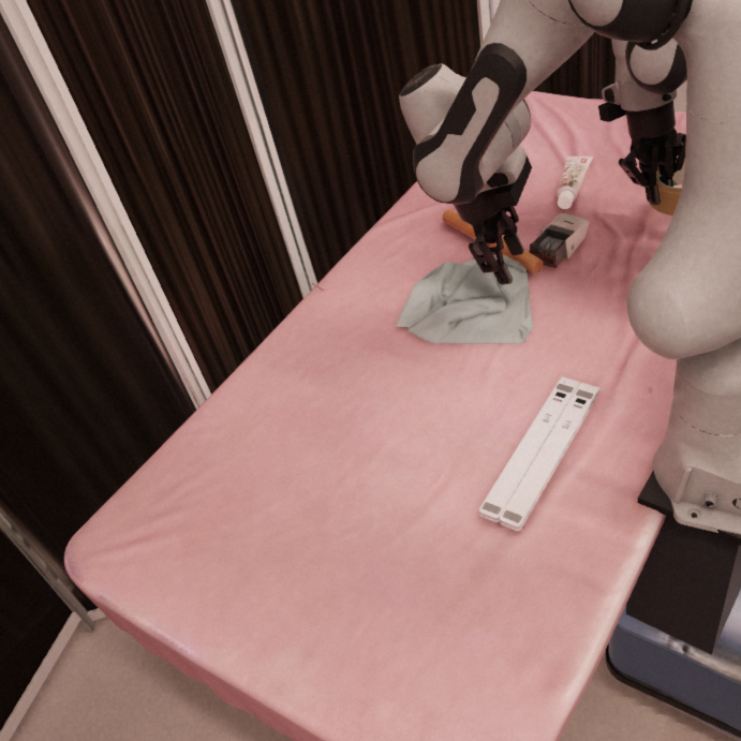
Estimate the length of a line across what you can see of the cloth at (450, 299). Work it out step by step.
Real size ≈ 20.8 cm
Opposite edges: (407, 299), (529, 299)
Apparent size = 529 - 407 = 122 px
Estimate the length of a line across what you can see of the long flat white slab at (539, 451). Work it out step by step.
Real size ≈ 6.4 cm
Opposite edges: (521, 441), (559, 463)
Apparent size = √((559 - 521)² + (463 - 441)²) = 44 px
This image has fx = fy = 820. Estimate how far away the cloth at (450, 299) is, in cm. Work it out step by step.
Distance = focal length · real size / apparent size = 820 · 20.8 / 122 = 139.8 cm
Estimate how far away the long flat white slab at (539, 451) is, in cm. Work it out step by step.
Distance = focal length · real size / apparent size = 820 · 6.4 / 44 = 119.3 cm
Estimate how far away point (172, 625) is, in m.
1.071
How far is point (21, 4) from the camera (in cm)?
107.4
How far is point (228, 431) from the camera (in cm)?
129.5
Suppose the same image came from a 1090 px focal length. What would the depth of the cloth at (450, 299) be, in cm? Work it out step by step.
Distance = focal length · real size / apparent size = 1090 · 20.8 / 122 = 185.8 cm
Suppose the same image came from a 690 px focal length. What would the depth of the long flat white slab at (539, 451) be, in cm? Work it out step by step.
Distance = focal length · real size / apparent size = 690 · 6.4 / 44 = 100.4 cm
